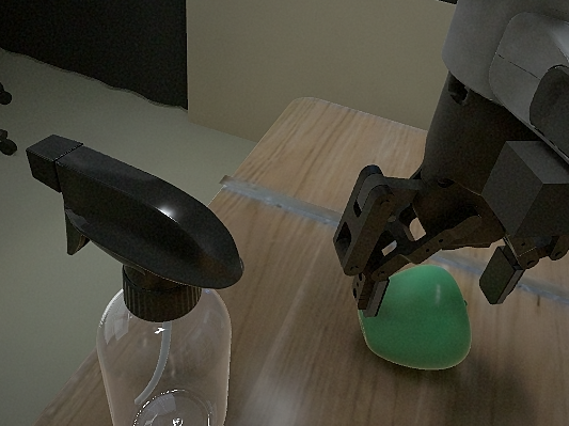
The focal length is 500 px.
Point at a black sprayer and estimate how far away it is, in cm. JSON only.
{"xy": [117, 194], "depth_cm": 18.1}
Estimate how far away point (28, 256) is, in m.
1.46
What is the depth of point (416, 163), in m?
0.56
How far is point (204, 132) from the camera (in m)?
2.10
